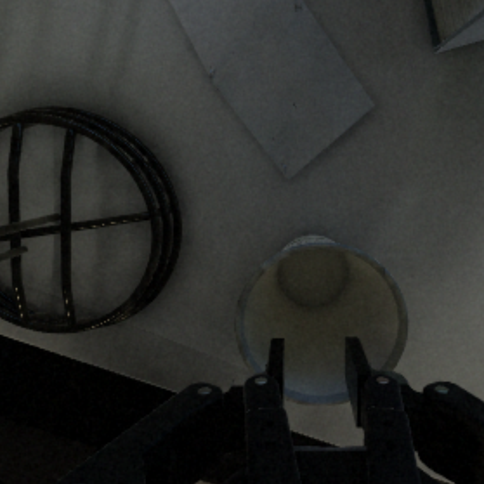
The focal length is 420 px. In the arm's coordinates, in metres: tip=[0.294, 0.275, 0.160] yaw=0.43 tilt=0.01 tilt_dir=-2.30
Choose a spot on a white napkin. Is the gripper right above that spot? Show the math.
White napkin: pixel (278, 94)
Spot straight below the gripper: (309, 278)
Gap right in the picture ~ -0.023 m
Gap up in the picture ~ 0.133 m
Picture right, in the arm's axes = (cos(yaw), sin(yaw)) = (cos(0.43), sin(0.43)) = (0.909, 0.417)
Picture up, in the arm's axes = (-sin(yaw), cos(yaw)) = (-0.417, 0.909)
Move = gap right * picture right + gap up * picture up = -0.023 * (0.909, 0.417) + 0.133 * (-0.417, 0.909) = (-0.076, 0.111) m
New position = tip + move = (0.294, 0.275) + (-0.076, 0.111) = (0.218, 0.386) m
Distance to move = sqrt((-0.076)**2 + 0.111**2) = 0.135 m
Lined up (within 0.02 m)? 0.135 >= 0.02, so no
